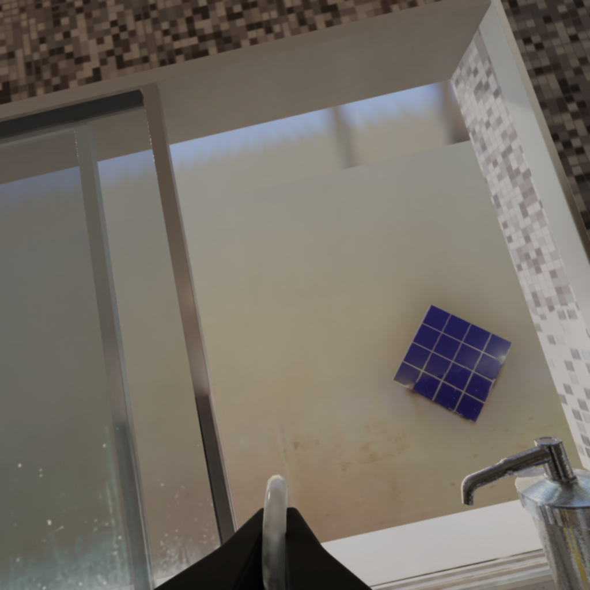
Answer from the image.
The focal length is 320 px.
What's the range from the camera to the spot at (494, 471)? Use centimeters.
28.8
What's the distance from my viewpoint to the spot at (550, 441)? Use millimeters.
298
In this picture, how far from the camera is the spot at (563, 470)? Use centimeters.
28.6
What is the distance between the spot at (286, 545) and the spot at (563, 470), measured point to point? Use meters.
0.348
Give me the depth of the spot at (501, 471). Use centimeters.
28.7
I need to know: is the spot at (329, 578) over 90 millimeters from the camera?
No.
